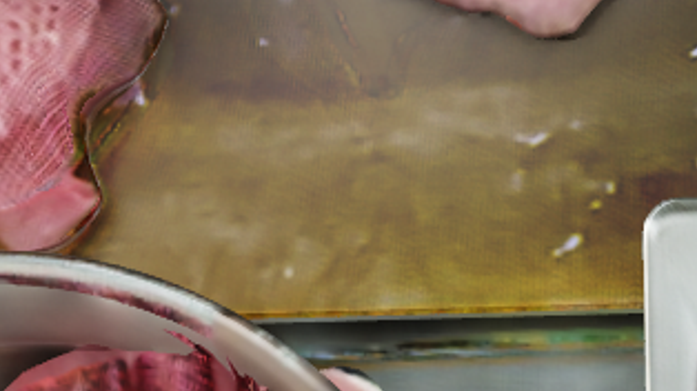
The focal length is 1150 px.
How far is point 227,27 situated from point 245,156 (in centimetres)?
5.3

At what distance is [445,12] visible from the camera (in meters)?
0.443

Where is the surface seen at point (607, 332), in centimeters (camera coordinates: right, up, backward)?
(9.9, -5.2, -43.6)

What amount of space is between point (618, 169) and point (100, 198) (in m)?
0.197

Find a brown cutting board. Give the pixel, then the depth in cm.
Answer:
(369,87), 44.2 cm

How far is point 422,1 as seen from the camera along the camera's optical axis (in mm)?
445

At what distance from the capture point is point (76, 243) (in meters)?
0.450

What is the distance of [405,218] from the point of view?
0.431 meters

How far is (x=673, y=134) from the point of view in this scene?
420 mm

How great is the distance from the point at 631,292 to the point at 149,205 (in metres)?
0.185

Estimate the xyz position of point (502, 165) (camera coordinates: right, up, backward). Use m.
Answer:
(0.058, 0.011, -0.428)

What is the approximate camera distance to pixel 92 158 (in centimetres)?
45.6

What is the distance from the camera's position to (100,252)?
44.8 centimetres

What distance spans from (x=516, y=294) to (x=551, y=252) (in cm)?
2.0

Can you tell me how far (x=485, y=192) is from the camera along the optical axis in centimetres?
42.8
